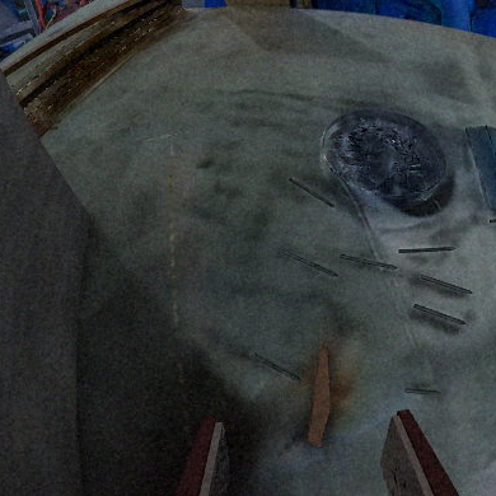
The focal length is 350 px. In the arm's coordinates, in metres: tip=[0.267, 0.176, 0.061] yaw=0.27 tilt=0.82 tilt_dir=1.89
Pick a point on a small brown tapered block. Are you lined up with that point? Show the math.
Small brown tapered block: pixel (321, 410)
Spot straight below the gripper: (302, 442)
Offset right in the image ≈ 0.012 m
Offset up in the image ≈ 0.021 m
Image right, in the arm's axes = (cos(yaw), sin(yaw)) = (cos(0.27), sin(0.27)) = (0.964, 0.267)
Image up, in the arm's axes = (-sin(yaw), cos(yaw)) = (-0.267, 0.964)
Move = offset right · image right + offset up · image up = 0.012 · (0.964, 0.267) + 0.021 · (-0.267, 0.964) = (0.006, 0.023) m
New position = tip + move = (0.267, 0.176) + (0.006, 0.023) = (0.273, 0.199) m
Distance to move = √(0.006² + 0.023²) = 0.024 m
Lined up (within 0.02 m)? 0.024 ≥ 0.02, so no
